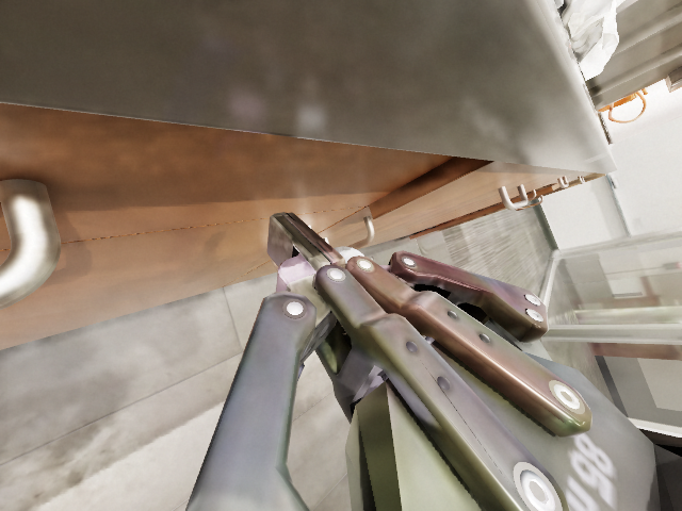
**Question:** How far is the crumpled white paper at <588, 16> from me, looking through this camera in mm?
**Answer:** The z-distance from the camera to the crumpled white paper at <588, 16> is 268 millimeters.

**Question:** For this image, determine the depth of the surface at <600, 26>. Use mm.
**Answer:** The depth of the surface at <600, 26> is 258 millimeters.

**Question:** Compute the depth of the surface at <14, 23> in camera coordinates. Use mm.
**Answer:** Looking through the camera, the surface at <14, 23> is about 22 millimeters away.

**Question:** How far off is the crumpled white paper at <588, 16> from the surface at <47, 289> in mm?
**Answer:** The Euclidean distance from the surface at <47, 289> to the crumpled white paper at <588, 16> measures 568 millimeters.

